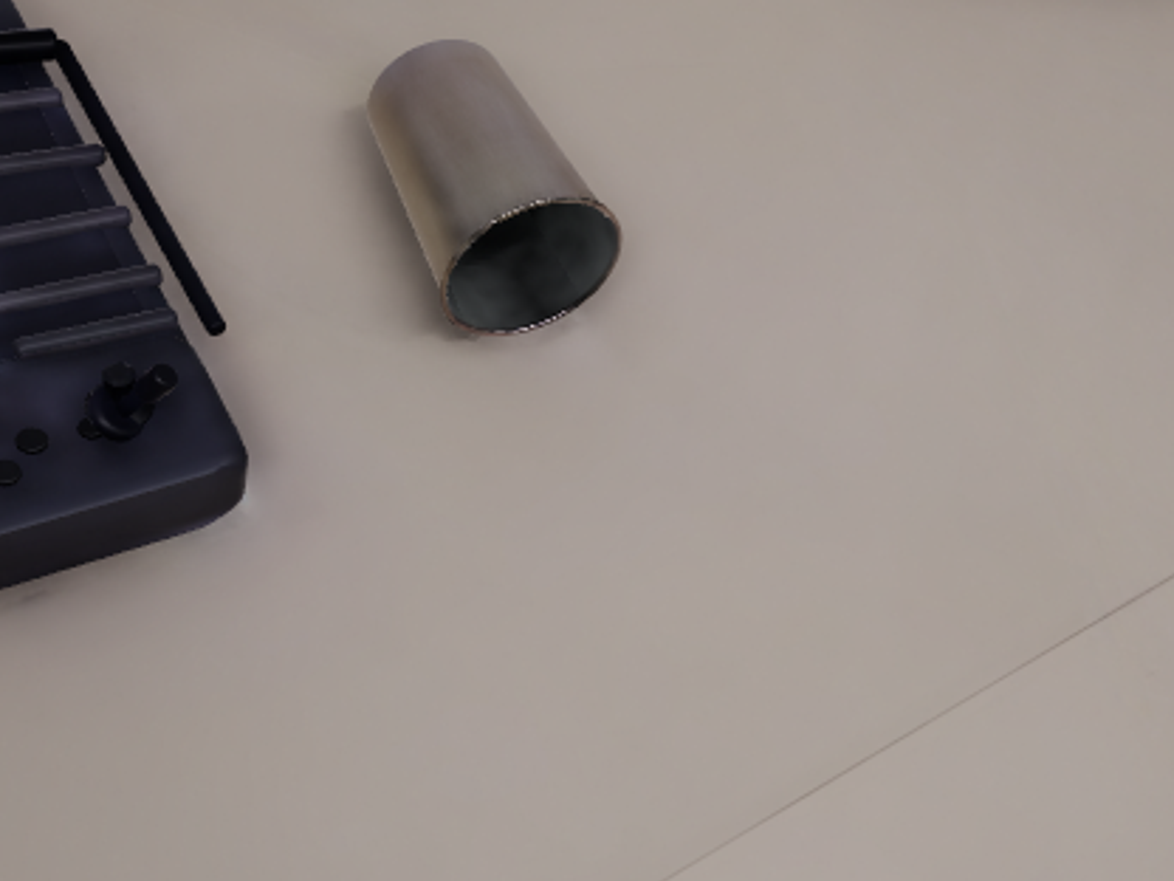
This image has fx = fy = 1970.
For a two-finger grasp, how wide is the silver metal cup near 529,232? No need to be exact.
5 cm

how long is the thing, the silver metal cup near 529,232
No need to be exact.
10 cm

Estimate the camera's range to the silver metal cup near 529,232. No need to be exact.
65 cm

